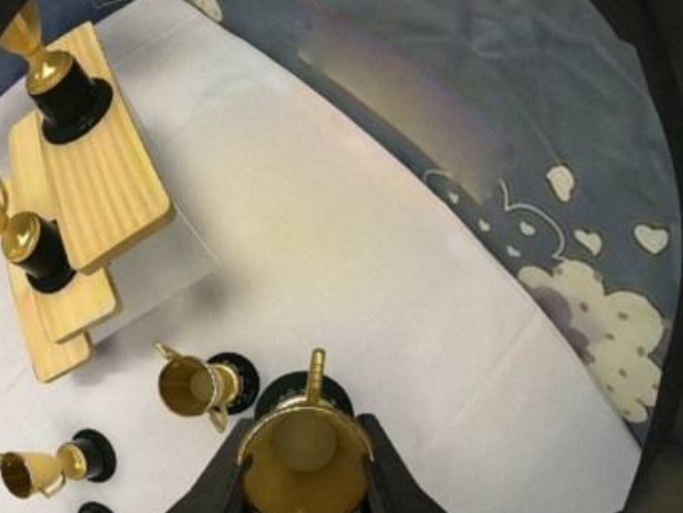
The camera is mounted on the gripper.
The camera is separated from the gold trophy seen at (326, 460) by 102mm.
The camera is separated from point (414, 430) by 247mm.
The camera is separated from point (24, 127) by 195mm.
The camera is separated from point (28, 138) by 192mm.
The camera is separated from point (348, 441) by 94mm.
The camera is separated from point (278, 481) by 87mm.
